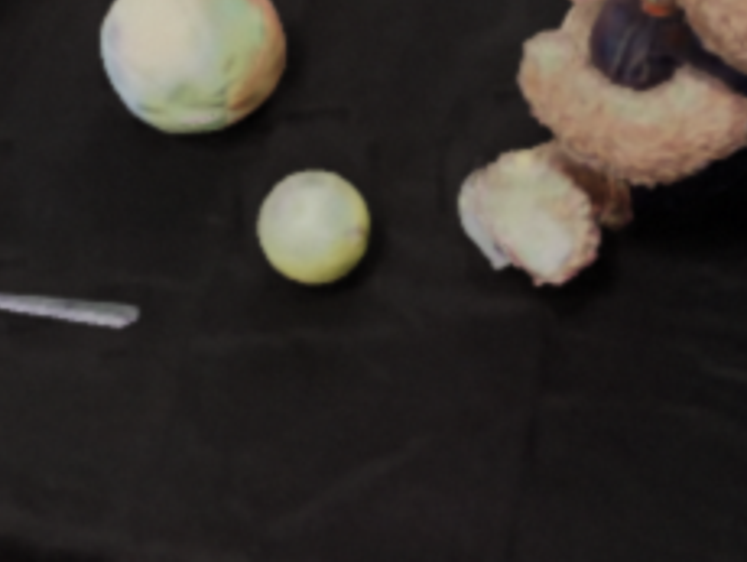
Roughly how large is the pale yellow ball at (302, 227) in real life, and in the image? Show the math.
Real span: about 6.3 cm
Endpoints: (256, 227), (370, 227)
Span in the image = 370 - 256 = 114 px
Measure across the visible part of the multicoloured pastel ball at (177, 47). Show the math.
Real span: about 11.2 cm
Endpoints: (100, 47), (285, 47)
Span in the image = 285 - 100 = 185 px
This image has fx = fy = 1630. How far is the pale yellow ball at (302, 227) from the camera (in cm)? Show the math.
Distance from the camera = focal length * real span / span in the image = 1630 * 6.3 / 114 = 90.1 cm
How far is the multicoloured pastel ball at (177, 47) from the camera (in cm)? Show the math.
Distance from the camera = focal length * real span / span in the image = 1630 * 11.2 / 185 = 98.7 cm
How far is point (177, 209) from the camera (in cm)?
98.8
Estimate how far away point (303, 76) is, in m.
1.055
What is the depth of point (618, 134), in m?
0.865
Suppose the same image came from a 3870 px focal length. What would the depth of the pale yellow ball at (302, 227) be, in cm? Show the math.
Distance from the camera = focal length * real span / span in the image = 3870 * 6.3 / 114 = 213.9 cm
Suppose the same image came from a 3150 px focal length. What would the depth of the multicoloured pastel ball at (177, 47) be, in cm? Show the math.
Distance from the camera = focal length * real span / span in the image = 3150 * 11.2 / 185 = 190.7 cm
